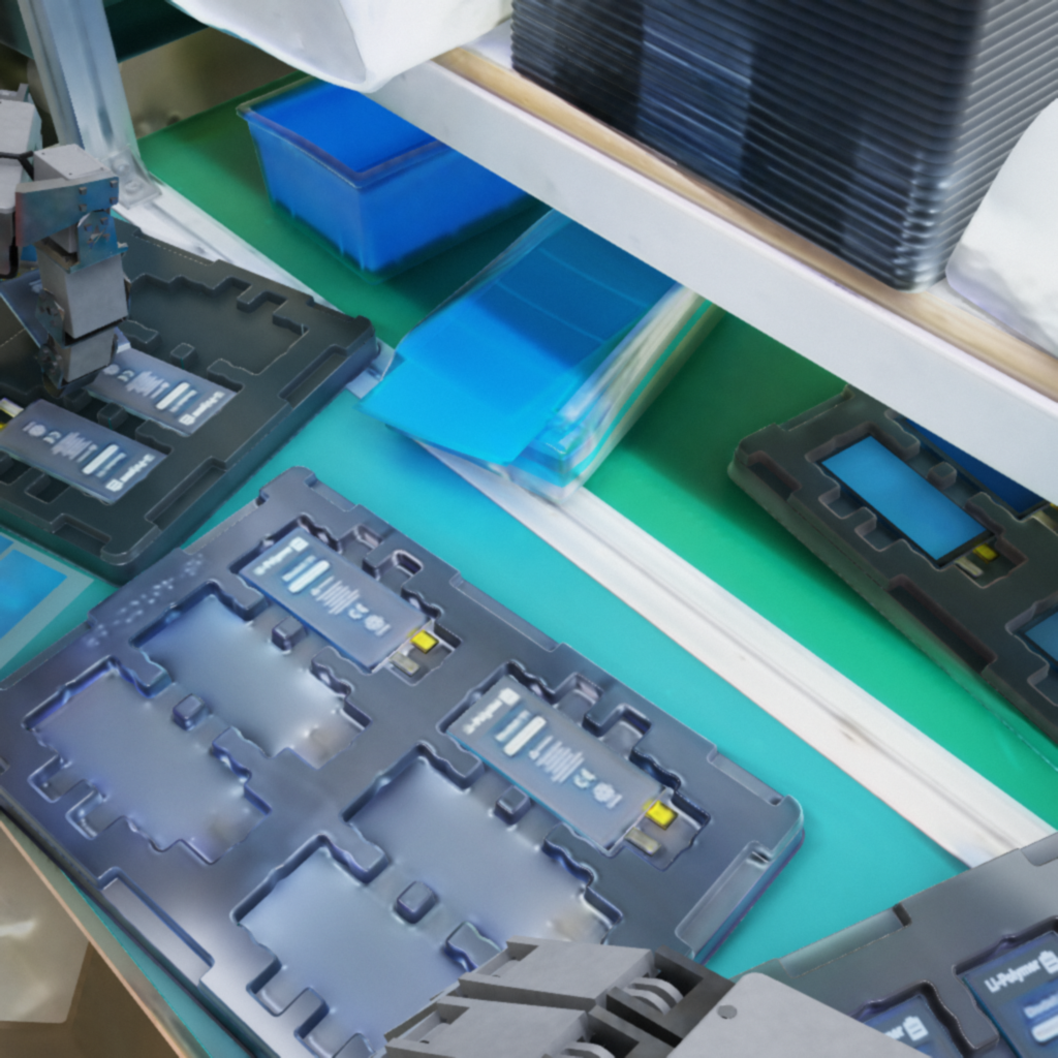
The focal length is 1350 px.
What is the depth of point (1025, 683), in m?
0.659
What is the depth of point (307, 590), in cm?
68.8
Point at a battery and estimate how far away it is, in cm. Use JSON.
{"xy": [592, 784], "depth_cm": 61.1}
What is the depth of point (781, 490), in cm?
75.6
